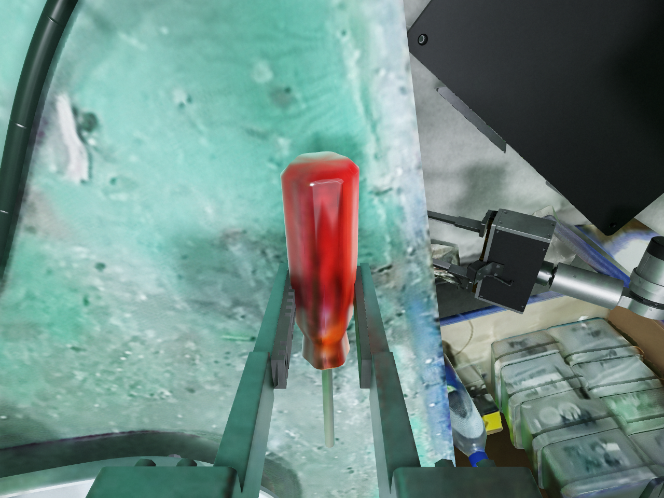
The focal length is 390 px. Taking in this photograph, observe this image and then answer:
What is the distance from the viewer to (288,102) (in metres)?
0.14

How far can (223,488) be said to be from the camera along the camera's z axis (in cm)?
7.0

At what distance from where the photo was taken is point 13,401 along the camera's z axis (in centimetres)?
21.1

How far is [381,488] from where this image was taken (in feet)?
0.30

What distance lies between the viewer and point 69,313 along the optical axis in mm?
184

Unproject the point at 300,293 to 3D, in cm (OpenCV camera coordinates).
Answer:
(-1.2, 1.6, 14.4)

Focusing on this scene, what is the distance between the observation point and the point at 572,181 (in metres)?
0.61

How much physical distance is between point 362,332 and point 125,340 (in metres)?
0.14

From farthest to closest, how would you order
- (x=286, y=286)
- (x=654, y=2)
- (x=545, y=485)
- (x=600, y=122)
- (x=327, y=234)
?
1. (x=545, y=485)
2. (x=600, y=122)
3. (x=654, y=2)
4. (x=286, y=286)
5. (x=327, y=234)

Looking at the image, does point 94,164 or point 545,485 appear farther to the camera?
point 545,485

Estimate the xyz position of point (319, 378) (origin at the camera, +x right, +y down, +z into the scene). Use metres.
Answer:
(-0.007, 0.076, 0.230)

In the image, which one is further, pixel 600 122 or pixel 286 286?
pixel 600 122

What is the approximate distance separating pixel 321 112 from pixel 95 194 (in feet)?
0.31

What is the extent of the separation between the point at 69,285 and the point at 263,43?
0.441 ft

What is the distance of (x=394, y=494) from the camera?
7.2 centimetres

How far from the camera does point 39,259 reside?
6.57 inches

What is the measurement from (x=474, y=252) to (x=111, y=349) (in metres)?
1.02

